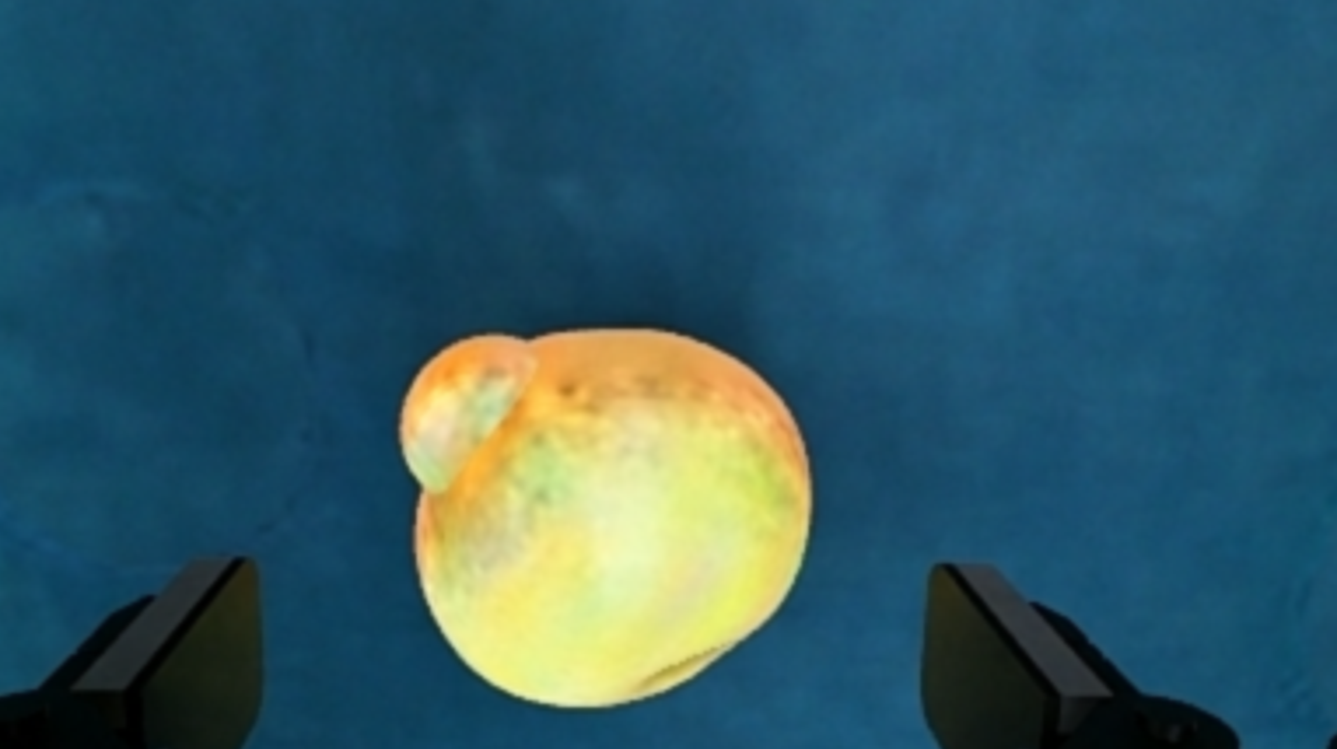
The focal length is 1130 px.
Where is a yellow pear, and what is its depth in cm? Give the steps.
Location: (540, 449)
Opposite edges: (417, 528), (811, 505)
Size in pixels = sqrt((811 - 417)**2 + (528 - 505)**2) = 395 px
True size ~ 7.0 cm
Depth = focal length * true size / size in pixels = 1130 * 7.0 / 395 = 20.0 cm
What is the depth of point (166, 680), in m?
0.111
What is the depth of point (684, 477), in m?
0.184
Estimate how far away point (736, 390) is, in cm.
19.8
